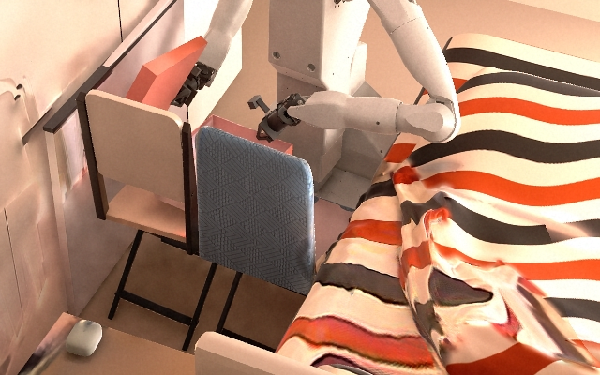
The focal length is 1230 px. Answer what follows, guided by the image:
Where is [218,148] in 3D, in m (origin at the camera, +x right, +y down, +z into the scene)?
(-0.214, -0.103, 3.252)

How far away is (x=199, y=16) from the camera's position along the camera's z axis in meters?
4.436

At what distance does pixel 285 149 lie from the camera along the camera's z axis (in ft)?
12.396

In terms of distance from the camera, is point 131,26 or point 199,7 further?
point 199,7

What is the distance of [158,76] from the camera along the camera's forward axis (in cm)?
351.4

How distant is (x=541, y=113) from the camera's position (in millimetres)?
3817

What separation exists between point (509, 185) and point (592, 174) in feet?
0.830

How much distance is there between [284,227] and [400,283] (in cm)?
34.9

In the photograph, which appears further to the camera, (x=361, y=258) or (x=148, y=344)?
(x=361, y=258)

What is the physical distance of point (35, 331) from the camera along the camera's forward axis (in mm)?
3813

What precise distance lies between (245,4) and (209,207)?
91.4 cm

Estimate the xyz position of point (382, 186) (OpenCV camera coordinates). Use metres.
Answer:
(0.247, -0.004, 3.664)

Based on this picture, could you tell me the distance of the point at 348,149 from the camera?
13.552ft

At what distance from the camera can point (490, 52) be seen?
414.9 centimetres

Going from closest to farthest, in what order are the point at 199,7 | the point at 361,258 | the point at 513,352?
1. the point at 513,352
2. the point at 361,258
3. the point at 199,7

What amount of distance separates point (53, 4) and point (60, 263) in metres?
0.881

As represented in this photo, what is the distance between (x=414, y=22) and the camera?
347.6 cm
